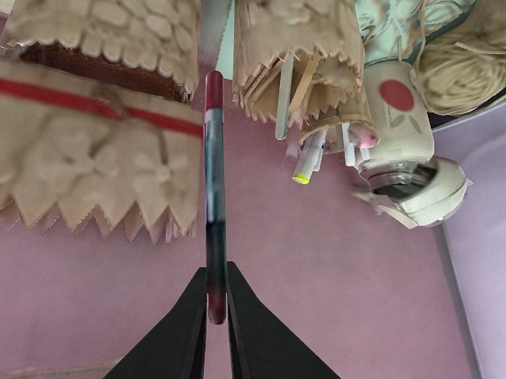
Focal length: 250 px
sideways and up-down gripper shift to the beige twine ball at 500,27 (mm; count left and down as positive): -222, -120
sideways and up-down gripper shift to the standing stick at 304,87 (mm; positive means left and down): -79, -75
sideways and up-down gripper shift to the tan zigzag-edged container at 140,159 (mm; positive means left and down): 46, -35
